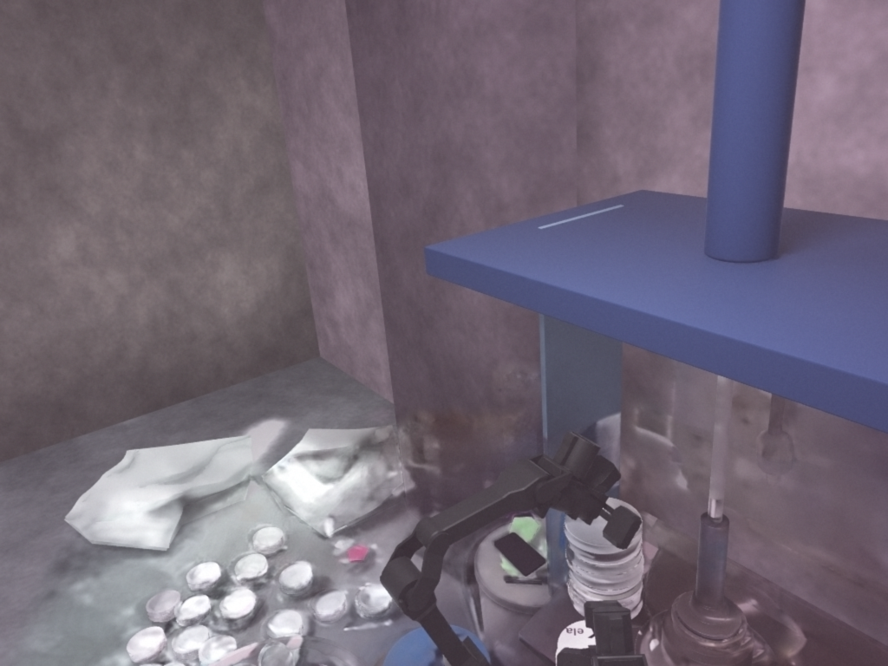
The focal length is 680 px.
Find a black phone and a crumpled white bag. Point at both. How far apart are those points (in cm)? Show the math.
Black phone: at (510, 549), depth ~ 188.2 cm
Crumpled white bag: at (151, 492), depth ~ 262.3 cm
Difference in the image plane ~ 130.6 cm
Depth difference = 262.3 - 188.2 = 74.1 cm
Distance = sqrt(difference in the image plane**2 + depth difference**2) = sqrt(130.6**2 + 74.1**2) = 150.2 cm
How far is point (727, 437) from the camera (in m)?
1.096
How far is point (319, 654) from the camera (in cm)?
193.1
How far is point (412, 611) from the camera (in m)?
1.009
